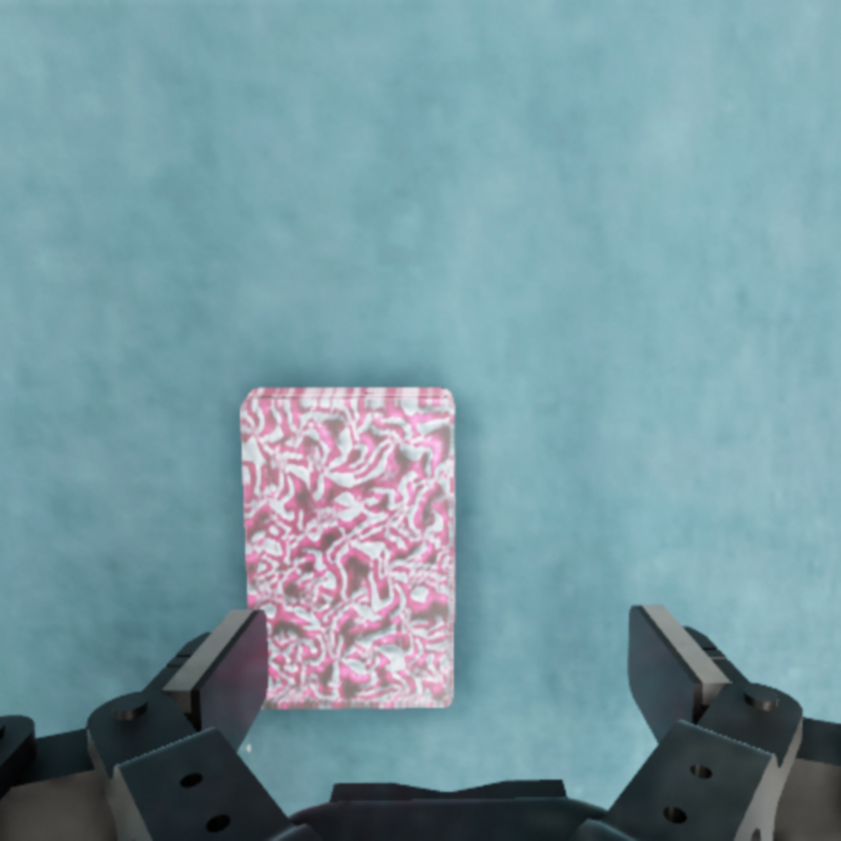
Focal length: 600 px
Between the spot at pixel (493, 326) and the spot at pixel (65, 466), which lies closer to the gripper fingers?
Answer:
The spot at pixel (493, 326)
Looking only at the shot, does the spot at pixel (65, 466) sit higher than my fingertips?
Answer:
Yes
